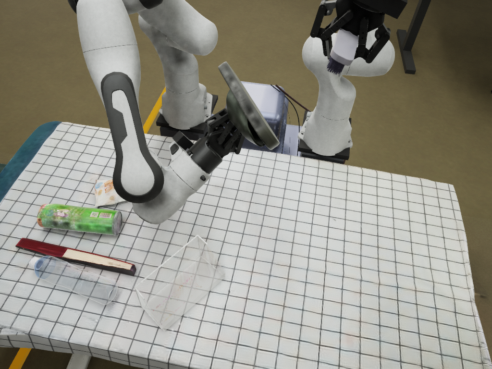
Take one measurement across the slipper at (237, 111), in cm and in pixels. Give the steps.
Physical size ≈ 6.7 cm
Opposite edges: (228, 118), (254, 101)
Apparent size = √((254 - 228)² + (118 - 101)²) = 31 px
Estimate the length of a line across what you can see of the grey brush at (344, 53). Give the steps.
Physical size ≈ 3.9 cm
Opposite edges: (331, 49), (354, 56)
Apparent size = √((354 - 331)² + (56 - 49)²) = 24 px
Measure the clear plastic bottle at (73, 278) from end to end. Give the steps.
Physical size ≈ 21.0 cm
Opposite edges: (35, 263), (115, 295)
Apparent size = √((115 - 35)² + (295 - 263)²) = 86 px
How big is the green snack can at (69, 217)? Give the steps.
Physical size ≈ 19.8 cm
Opposite edges: (38, 214), (111, 222)
Apparent size = √((111 - 38)² + (222 - 214)²) = 73 px
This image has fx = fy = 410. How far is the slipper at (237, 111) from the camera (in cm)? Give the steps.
Distance from the camera = focal length × physical size / apparent size = 410 × 6.7 / 31 = 88.6 cm
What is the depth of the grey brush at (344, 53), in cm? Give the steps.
Distance from the camera = focal length × physical size / apparent size = 410 × 3.9 / 24 = 66.6 cm
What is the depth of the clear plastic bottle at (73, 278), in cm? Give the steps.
Distance from the camera = focal length × physical size / apparent size = 410 × 21.0 / 86 = 100.1 cm
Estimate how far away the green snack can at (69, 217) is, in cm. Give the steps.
Distance from the camera = focal length × physical size / apparent size = 410 × 19.8 / 73 = 111.2 cm
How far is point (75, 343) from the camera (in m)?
0.94
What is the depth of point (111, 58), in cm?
80.0
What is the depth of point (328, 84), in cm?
117.3
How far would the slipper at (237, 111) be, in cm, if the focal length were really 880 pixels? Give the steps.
Distance from the camera = focal length × physical size / apparent size = 880 × 6.7 / 31 = 190.2 cm
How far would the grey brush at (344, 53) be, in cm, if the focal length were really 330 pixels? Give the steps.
Distance from the camera = focal length × physical size / apparent size = 330 × 3.9 / 24 = 53.6 cm
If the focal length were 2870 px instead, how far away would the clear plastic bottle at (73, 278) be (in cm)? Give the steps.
Distance from the camera = focal length × physical size / apparent size = 2870 × 21.0 / 86 = 700.8 cm
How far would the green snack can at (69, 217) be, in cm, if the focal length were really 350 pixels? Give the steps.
Distance from the camera = focal length × physical size / apparent size = 350 × 19.8 / 73 = 94.9 cm
